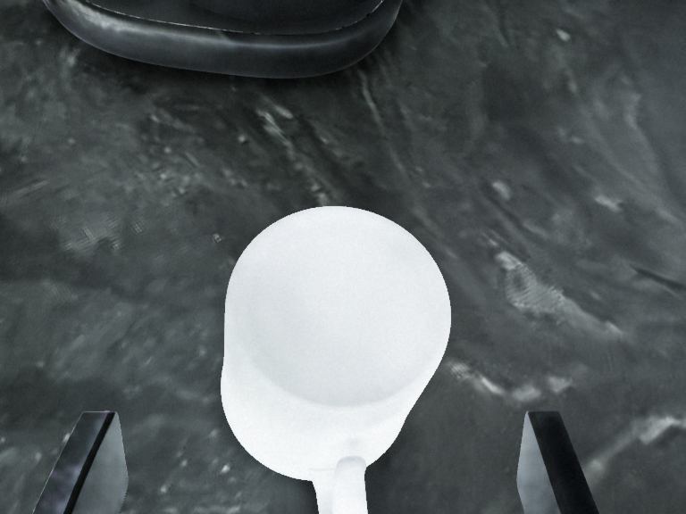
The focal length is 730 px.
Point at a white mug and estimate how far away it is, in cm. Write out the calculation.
Location: (298, 310)
Endpoints: (225, 305), (418, 397)
Size in pixels = sqrt((418 - 225)^2 + (397 - 305)^2) = 214 px
Real size ≈ 5.9 cm
Depth = focal length * real size / size in pixels = 730 * 5.9 / 214 = 20.1 cm
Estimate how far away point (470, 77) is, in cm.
35.4
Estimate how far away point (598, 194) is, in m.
0.333
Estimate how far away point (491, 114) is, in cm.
34.6
